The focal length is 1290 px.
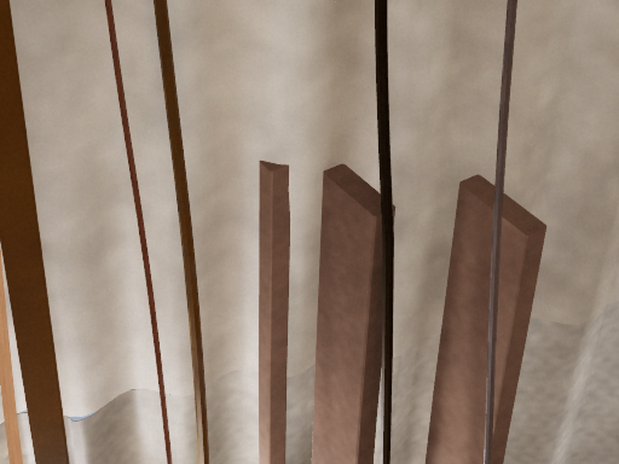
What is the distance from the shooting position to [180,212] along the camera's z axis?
728 mm

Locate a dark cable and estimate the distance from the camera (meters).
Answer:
(383, 139), 0.709 meters

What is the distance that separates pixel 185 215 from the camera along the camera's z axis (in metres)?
0.729

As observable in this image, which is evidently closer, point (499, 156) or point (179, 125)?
point (499, 156)

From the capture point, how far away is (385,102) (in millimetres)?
698

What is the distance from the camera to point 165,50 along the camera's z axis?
2.238ft

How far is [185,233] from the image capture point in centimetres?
73.4

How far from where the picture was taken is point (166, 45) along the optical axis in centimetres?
68.1

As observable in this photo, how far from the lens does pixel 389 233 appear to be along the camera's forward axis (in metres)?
0.738

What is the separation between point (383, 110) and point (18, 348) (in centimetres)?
23.8

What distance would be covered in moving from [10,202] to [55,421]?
0.556ft

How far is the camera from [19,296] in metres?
0.677

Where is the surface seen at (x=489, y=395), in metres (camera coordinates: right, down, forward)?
(0.096, 0.087, 0.687)

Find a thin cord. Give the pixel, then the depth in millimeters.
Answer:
[499, 190], 620 millimeters

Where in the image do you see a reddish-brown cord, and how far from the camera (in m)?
[138, 202], 0.634 m

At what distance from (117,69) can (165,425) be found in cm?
21.2

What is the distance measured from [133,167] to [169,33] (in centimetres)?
9.3

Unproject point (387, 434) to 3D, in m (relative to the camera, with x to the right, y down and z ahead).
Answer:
(0.050, 0.129, 0.819)

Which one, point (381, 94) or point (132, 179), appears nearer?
point (132, 179)

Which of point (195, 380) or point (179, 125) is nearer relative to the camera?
point (179, 125)
